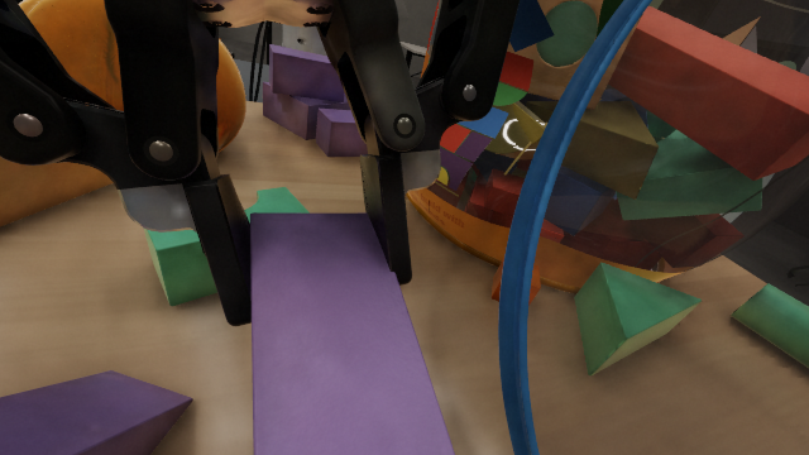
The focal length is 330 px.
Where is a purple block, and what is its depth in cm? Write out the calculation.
Location: (349, 398)
Edges: (252, 395), (434, 392)
Size in the image = √((434 - 252)² + (395 - 392)²) = 182 px
Actual size ≈ 3.7 cm
Distance from the camera = focal length × actual size / size in the image = 330 × 3.7 / 182 = 6.7 cm
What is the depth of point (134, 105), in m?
0.062
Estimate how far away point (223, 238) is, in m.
0.076
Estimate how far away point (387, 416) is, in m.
0.068
